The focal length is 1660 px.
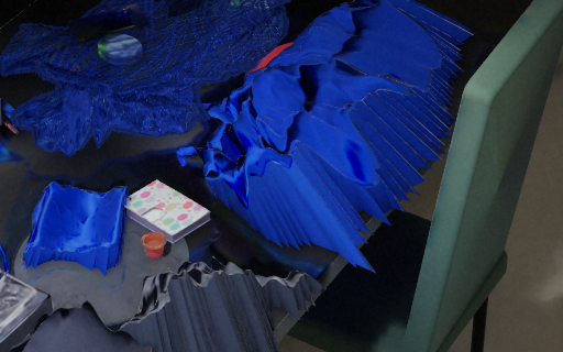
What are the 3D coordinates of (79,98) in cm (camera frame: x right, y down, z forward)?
(-42.4, -16.3, 347.8)

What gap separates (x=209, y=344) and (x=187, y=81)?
887 millimetres

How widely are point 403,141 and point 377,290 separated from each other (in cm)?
38.8

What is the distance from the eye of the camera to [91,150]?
3437mm

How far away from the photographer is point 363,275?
3.63 meters

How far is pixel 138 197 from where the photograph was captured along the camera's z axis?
10.769ft

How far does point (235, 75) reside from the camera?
3.62 m

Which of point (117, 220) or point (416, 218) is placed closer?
point (117, 220)

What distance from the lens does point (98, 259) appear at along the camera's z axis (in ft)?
10.35

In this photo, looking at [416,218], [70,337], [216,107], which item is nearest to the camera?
[70,337]

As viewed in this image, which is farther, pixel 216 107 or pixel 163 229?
pixel 216 107

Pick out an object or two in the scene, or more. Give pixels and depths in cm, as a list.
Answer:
- thin rectangular slab (125,17): 379.3 cm
- small red cup (156,245): 317.5 cm
- crumpled blue fabric (197,57): 366.5 cm
- round spool (127,46): 368.1 cm
- crumpled dark grey garment (167,306): 294.5 cm
- white dotted notebook (162,217): 323.3 cm

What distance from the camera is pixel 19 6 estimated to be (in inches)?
158.91

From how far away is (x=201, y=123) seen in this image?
350.1 cm

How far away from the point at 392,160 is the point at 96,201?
23.60 inches

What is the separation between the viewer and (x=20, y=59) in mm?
3682

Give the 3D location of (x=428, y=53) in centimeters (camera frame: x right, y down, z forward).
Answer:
(32.0, -26.8, 361.4)

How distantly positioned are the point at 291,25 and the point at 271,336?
1.01 m
